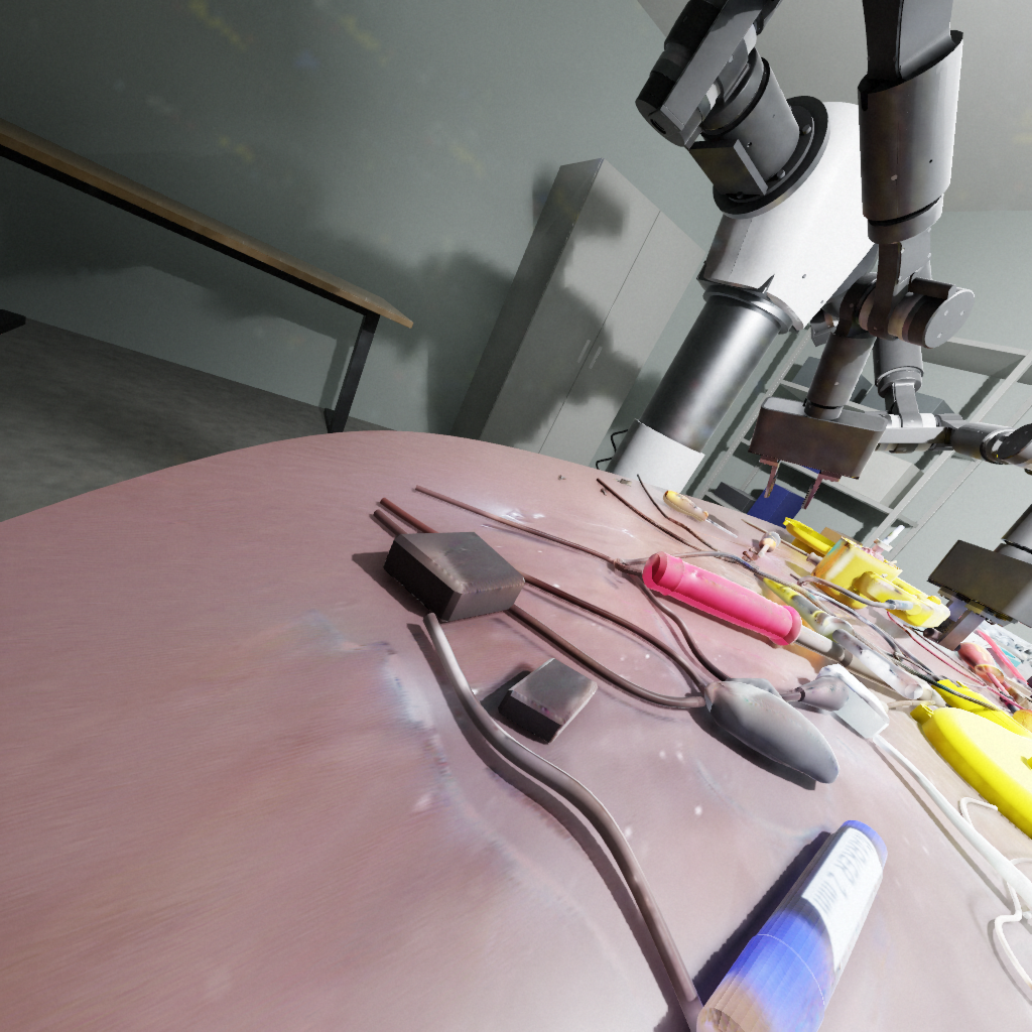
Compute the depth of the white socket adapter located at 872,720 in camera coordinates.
Around 28.3 cm

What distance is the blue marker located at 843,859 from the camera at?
Around 15.7 cm

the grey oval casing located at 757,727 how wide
Around 2.9 cm

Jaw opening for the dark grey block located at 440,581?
Around 5.8 cm

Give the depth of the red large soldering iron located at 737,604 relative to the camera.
Around 34.1 cm

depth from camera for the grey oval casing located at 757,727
Around 20.9 cm

